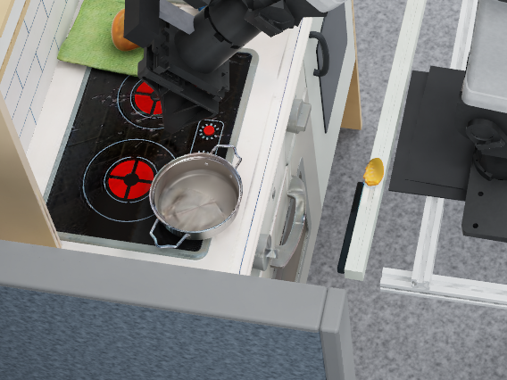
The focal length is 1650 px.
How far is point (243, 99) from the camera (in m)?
1.886
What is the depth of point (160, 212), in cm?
180.3
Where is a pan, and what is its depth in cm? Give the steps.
Position in the image: (208, 196)
Endpoints: (149, 198), (242, 194)
Span in pixels = √((242 - 149)² + (198 - 194)²) = 93 px
Real span ≈ 10.1 cm
Depth = focal length · real span / span in pixels = 1650 · 10.1 / 93 = 179.2 cm
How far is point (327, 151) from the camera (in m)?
2.292
